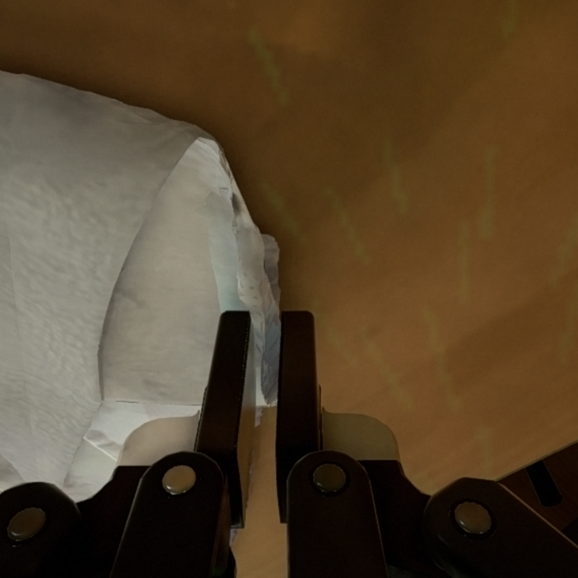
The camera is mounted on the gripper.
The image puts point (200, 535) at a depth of 7 centimetres.
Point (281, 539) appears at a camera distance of 20 centimetres.
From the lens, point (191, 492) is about 7 centimetres away.
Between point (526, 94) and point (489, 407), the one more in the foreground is point (526, 94).
